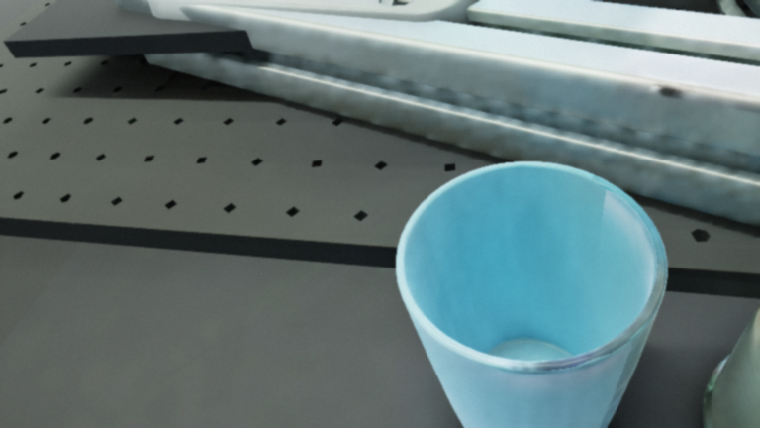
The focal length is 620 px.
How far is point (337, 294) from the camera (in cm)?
19.9
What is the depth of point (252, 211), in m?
0.220
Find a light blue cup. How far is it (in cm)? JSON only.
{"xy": [518, 256], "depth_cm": 15.0}
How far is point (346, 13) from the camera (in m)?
0.218
